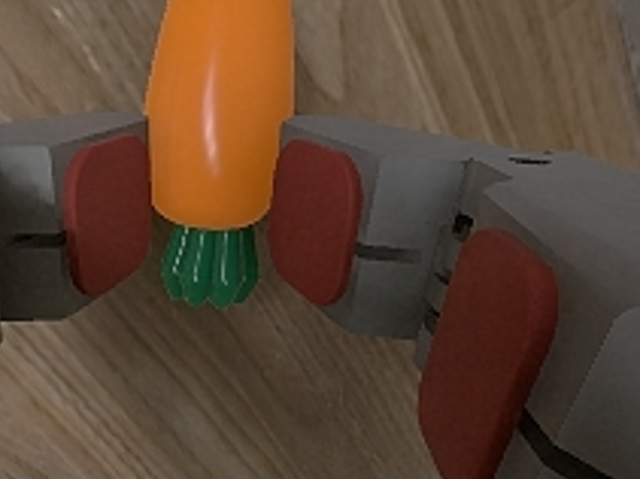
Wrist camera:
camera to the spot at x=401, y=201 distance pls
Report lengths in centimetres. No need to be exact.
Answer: Roughly 10 centimetres from the viewpoint.
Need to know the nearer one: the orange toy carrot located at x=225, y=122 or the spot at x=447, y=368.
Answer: The spot at x=447, y=368 is closest.
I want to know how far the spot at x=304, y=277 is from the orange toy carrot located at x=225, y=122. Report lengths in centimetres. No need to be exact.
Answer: 4 centimetres
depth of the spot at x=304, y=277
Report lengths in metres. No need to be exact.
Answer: 0.12 metres or so.
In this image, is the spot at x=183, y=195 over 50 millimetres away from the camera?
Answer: Yes.
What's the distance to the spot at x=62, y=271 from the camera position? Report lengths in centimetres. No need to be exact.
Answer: 10 centimetres.
